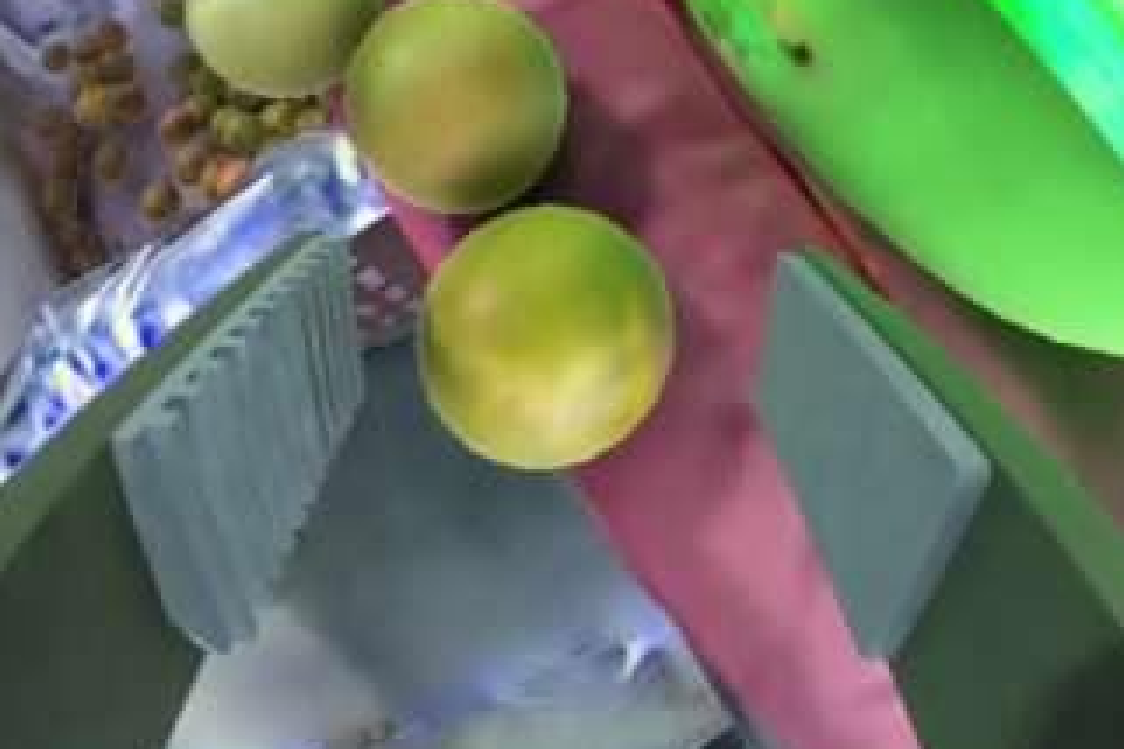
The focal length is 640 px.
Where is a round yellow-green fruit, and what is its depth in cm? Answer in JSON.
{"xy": [551, 337], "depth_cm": 7.6}
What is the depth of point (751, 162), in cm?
10.7
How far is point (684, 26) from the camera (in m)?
0.123
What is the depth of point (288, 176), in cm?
18.6
